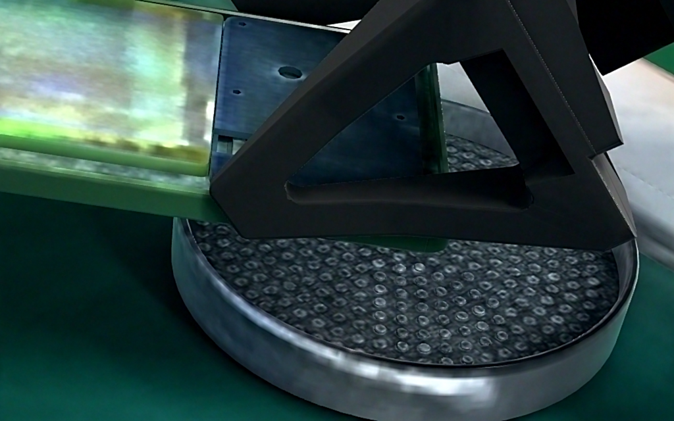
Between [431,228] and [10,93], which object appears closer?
[431,228]

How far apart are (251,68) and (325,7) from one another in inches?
1.32

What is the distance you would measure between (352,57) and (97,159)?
67 mm

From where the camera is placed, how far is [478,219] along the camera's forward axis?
1.060 feet

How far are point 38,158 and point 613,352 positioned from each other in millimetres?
162

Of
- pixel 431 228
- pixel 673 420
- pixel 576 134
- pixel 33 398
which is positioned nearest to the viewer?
pixel 576 134

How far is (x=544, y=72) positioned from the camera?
29.6 cm

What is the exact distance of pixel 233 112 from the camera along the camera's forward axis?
1.193 feet

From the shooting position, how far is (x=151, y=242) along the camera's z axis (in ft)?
1.430

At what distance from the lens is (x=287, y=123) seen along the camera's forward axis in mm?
320

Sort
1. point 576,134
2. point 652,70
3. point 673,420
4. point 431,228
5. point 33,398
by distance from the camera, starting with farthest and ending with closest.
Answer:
1. point 652,70
2. point 673,420
3. point 33,398
4. point 431,228
5. point 576,134

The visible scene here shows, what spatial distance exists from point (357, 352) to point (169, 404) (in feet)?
0.149

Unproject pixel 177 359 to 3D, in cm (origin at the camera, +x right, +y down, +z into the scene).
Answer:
(-3.8, 3.6, 40.0)

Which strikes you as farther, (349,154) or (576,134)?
(349,154)

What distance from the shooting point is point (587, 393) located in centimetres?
41.2

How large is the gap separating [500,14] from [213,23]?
0.396ft

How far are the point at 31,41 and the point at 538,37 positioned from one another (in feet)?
0.429

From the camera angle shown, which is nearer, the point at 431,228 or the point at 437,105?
the point at 431,228

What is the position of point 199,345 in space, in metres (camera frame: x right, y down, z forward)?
(-0.033, 0.033, 0.406)

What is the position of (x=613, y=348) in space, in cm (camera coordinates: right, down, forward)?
(7.0, 3.5, 42.7)

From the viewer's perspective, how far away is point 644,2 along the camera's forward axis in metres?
0.353

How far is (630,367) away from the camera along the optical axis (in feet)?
1.385

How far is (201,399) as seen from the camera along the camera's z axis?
1.281 ft
